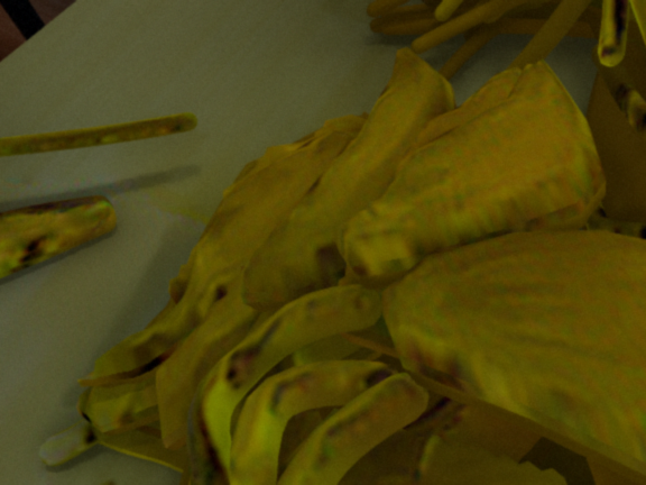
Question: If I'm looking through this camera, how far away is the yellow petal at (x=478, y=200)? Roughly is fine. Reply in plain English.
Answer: Its depth is about 17cm.

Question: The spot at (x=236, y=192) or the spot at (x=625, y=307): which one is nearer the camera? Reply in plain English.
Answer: The closer one is the spot at (x=625, y=307).

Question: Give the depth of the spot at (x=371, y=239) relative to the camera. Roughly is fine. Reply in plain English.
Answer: Approximately 17cm.

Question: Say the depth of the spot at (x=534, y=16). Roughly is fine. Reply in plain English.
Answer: About 33cm.

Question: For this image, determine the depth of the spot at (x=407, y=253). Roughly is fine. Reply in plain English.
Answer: Around 17cm.

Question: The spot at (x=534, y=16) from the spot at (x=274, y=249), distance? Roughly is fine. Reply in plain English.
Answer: 19cm or so.

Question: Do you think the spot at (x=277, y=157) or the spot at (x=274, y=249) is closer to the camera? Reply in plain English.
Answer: Pretty sure it's the spot at (x=274, y=249).

